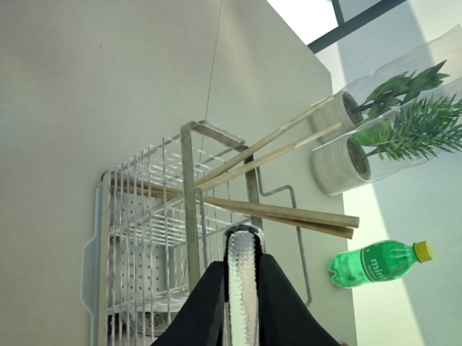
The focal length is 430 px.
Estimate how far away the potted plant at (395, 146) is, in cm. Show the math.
True span ≈ 10.5 cm
Opposite edges: (382, 114), (405, 168)
Apparent span = sqrt((405 - 382)^2 + (168 - 114)^2) = 59 px
Depth = focal length * true span / apparent span = 430 * 10.5 / 59 = 76.5 cm
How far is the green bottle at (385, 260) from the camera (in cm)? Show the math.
True span ≈ 14.2 cm
Opposite edges: (332, 276), (415, 252)
Apparent span = sqrt((415 - 332)^2 + (276 - 252)^2) = 86 px
Depth = focal length * true span / apparent span = 430 * 14.2 / 86 = 71.0 cm
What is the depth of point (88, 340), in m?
0.38
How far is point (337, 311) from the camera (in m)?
0.72
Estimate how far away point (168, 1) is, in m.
0.66
